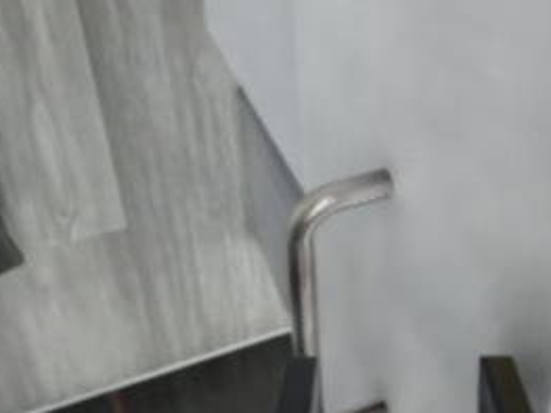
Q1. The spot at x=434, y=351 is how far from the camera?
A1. The estimated depth of the spot at x=434, y=351 from the camera is 22.3 centimeters.

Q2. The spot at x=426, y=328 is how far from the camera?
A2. The estimated depth of the spot at x=426, y=328 from the camera is 22.5 centimeters.

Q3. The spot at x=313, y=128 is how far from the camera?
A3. The estimated depth of the spot at x=313, y=128 from the camera is 28.3 centimeters.

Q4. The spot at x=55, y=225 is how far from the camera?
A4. The estimated depth of the spot at x=55, y=225 from the camera is 109.6 centimeters.

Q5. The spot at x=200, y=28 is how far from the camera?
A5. The estimated depth of the spot at x=200, y=28 from the camera is 98.7 centimeters.

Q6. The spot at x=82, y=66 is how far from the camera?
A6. The estimated depth of the spot at x=82, y=66 from the camera is 97.1 centimeters.

